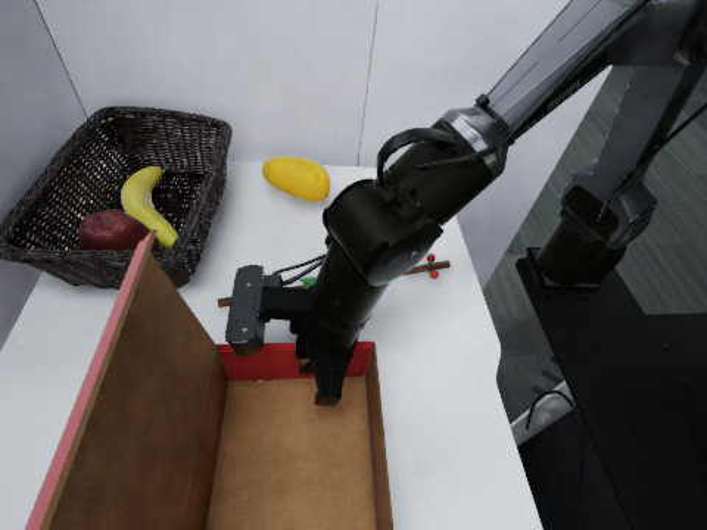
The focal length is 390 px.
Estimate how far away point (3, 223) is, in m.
0.416
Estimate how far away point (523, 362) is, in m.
1.393
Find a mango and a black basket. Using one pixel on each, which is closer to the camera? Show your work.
Mango: at (287, 178), depth ≈ 61.8 cm
Black basket: at (90, 273), depth ≈ 43.8 cm
Comparison: 43.8 < 61.8
Closer: black basket
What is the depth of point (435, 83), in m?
0.645
